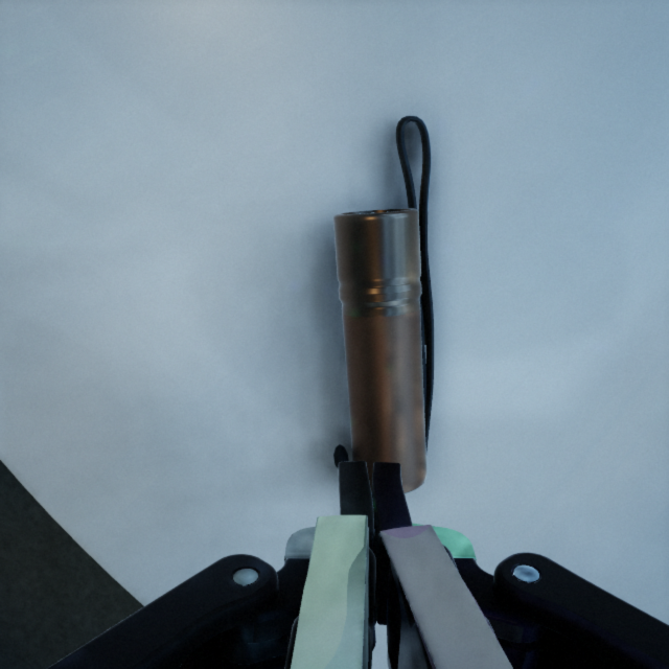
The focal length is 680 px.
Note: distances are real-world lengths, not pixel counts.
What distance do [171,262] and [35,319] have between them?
0.055 metres

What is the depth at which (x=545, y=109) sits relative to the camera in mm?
214

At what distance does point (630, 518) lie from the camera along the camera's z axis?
242 mm

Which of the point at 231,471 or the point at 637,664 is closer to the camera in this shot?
the point at 637,664

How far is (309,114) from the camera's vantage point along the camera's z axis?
220 millimetres

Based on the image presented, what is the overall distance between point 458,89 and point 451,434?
0.116 meters

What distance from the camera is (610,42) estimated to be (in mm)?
209

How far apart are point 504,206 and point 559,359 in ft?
0.182

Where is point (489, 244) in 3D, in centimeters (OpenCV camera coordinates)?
(5.2, -3.0, 22.5)

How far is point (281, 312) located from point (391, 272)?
49 millimetres

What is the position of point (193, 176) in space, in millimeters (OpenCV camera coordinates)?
(-47, -53, 227)

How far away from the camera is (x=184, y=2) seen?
0.215 metres

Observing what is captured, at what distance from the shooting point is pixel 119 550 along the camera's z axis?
0.259 meters

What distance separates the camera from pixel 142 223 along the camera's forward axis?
0.759 feet

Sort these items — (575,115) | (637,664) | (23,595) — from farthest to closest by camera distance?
(23,595), (575,115), (637,664)

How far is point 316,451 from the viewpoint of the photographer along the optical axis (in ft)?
0.804

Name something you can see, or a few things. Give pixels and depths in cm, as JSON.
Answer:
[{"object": "flashlight", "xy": [388, 391], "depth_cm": 21.1}]

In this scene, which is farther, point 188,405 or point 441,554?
point 188,405
